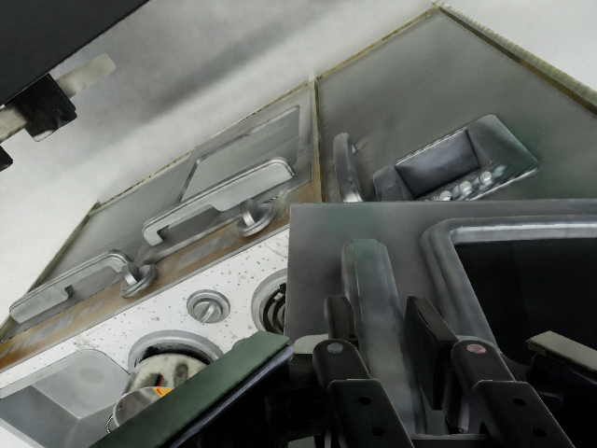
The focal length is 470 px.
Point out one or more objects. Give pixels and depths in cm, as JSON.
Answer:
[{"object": "oven knob", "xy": [135, 273], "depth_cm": 62.5}, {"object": "hob knob", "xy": [214, 309], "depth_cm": 56.4}]

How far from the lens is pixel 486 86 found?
53.1 cm

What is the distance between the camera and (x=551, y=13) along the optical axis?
919mm

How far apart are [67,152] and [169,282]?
0.670 meters

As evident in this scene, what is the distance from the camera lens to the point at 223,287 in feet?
1.862

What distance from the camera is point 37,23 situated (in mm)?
278

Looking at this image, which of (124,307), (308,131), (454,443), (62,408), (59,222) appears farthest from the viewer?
(59,222)

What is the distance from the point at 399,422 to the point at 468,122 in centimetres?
45.7

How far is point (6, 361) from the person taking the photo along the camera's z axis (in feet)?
2.269

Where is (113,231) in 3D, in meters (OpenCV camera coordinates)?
(-0.361, 0.014, 0.917)

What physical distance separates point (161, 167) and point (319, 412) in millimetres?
1035

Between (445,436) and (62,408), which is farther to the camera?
(62,408)

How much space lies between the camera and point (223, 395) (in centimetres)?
9.9

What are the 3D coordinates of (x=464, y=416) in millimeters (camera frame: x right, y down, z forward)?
(43, 50, 123)

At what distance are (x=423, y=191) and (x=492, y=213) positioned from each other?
251 mm

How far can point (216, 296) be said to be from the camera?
0.568m

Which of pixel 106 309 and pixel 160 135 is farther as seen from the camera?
pixel 160 135

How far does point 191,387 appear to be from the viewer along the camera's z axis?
0.097m
